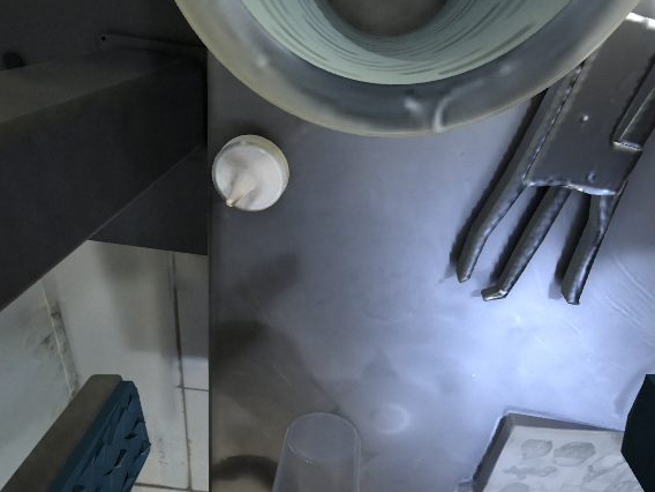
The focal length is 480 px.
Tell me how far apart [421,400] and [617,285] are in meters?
0.162

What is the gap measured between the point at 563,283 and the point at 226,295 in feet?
0.737

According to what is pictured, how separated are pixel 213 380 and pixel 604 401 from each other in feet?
0.977

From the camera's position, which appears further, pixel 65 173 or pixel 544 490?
pixel 65 173

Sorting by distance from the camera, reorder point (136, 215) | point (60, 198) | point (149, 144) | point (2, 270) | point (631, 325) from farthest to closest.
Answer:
point (136, 215)
point (149, 144)
point (60, 198)
point (2, 270)
point (631, 325)

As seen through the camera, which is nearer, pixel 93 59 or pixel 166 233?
pixel 93 59

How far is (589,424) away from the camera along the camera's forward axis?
0.363 m

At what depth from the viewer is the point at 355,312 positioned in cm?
33.5

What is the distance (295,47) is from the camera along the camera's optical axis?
0.317 feet

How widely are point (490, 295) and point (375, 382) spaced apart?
0.116 metres

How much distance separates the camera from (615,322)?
12.54 inches

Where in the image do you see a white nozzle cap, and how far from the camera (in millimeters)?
[241,180], 266 millimeters

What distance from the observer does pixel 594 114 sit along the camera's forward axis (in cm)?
24.2

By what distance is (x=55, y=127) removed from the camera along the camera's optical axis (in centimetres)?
43.4

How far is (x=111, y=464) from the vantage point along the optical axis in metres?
0.084

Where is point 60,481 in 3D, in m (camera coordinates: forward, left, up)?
(0.072, 0.038, -0.034)

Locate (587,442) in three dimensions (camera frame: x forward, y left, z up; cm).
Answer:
(36.5, -20.5, -15.5)

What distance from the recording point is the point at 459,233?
11.81 inches
